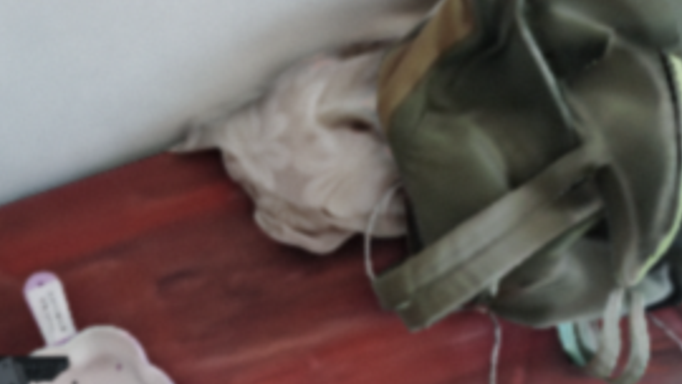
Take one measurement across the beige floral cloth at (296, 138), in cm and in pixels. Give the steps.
Real size ~ 16.1 cm
Opposite edges: (282, 75), (322, 252)
Size in the image = sqrt((322 - 282)**2 + (252 - 75)**2) = 181 px
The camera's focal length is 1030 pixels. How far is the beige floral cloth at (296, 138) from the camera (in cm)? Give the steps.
Distance = focal length * real size / size in the image = 1030 * 16.1 / 181 = 91.6 cm
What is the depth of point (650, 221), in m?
0.74
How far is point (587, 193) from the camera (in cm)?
77.0
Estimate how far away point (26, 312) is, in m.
0.94
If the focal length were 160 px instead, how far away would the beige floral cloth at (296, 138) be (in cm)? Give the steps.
Distance = focal length * real size / size in the image = 160 * 16.1 / 181 = 14.2 cm
